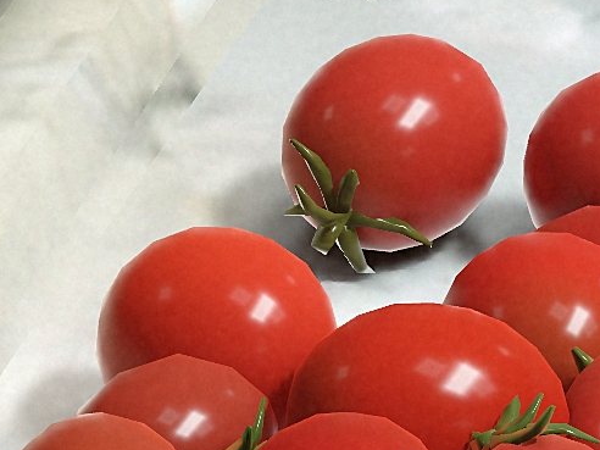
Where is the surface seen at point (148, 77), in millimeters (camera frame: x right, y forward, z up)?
(-20, 549, 19)

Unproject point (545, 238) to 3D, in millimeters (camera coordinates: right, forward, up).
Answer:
(28, 478, -2)

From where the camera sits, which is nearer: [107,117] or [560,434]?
[560,434]

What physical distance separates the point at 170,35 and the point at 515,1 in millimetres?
59

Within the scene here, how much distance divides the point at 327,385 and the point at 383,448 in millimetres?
20

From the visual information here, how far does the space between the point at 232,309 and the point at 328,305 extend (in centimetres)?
1.4

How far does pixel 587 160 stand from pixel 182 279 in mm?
67

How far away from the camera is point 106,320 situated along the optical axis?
18.45 inches

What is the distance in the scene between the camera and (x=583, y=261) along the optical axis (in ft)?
1.553

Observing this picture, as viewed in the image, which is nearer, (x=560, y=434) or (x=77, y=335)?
(x=560, y=434)

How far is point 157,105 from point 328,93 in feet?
0.137

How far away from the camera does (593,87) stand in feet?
1.689

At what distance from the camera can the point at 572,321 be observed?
0.467m

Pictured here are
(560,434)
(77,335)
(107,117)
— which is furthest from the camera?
(107,117)

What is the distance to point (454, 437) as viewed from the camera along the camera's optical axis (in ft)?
1.458

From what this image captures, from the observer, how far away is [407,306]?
1.490 feet

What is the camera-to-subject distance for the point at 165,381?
0.452m

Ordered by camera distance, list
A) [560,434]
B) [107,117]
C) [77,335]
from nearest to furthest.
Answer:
1. [560,434]
2. [77,335]
3. [107,117]

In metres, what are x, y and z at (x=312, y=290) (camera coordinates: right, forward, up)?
(0.001, 0.466, -0.007)

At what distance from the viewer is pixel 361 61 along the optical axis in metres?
0.516

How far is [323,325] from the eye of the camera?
1.527 ft

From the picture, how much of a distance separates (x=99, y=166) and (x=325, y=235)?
3.6cm
